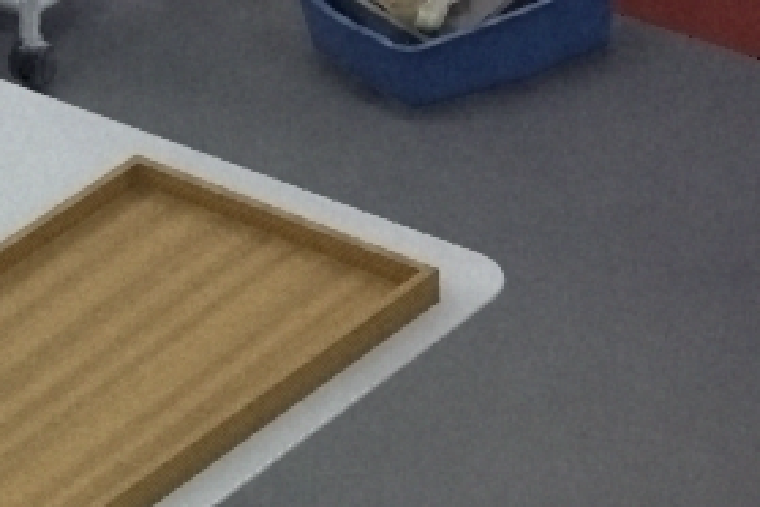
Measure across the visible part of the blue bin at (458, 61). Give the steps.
Physical span ≈ 26.7 cm
Edge pixels: (324, 54), (582, 54)
Apparent span = 582 - 324 = 258 px
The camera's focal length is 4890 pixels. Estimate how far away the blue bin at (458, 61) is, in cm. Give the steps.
Depth = focal length · physical span / apparent span = 4890 · 26.7 / 258 = 506.1 cm
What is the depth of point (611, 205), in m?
4.809
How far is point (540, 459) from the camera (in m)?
4.445
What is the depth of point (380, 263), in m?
3.199
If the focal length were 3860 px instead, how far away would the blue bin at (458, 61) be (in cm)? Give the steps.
Depth = focal length · physical span / apparent span = 3860 · 26.7 / 258 = 399.5 cm
